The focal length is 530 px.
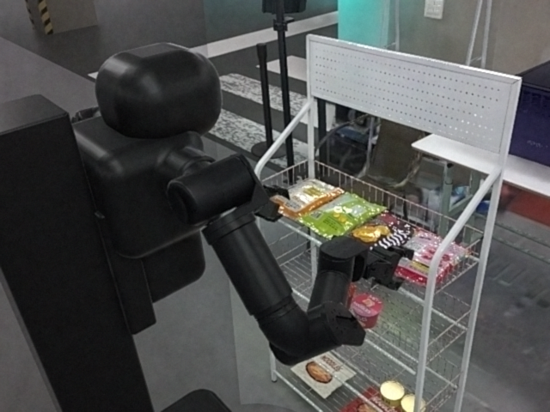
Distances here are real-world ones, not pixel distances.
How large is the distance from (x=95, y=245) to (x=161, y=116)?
0.886ft

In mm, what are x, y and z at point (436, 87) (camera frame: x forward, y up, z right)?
(1366, 308, 419)

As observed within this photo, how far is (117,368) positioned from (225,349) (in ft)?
4.380

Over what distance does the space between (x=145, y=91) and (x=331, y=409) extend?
1.624 m

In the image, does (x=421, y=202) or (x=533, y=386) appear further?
(x=421, y=202)

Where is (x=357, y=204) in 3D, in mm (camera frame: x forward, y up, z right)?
(1666, 4, 262)

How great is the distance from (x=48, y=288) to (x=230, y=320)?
1687mm

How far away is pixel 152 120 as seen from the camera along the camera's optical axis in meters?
0.919

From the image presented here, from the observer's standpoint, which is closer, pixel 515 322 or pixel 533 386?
pixel 533 386

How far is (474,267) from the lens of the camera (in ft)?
9.191

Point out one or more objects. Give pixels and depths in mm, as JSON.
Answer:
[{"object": "red container", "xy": [366, 305], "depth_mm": 1635}, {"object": "gold tin", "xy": [388, 393], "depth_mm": 1714}, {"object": "white wire rack", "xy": [505, 106], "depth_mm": 1242}, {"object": "green snack bag", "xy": [336, 221], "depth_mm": 1601}]

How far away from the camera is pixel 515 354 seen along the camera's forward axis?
2.278 metres

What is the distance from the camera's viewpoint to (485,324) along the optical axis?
2440mm

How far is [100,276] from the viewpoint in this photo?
39.41 inches

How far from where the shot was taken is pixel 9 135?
0.804 meters

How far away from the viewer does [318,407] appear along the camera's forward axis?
2109 millimetres

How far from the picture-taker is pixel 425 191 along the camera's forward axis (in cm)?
335.2

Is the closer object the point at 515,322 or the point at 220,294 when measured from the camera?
the point at 515,322
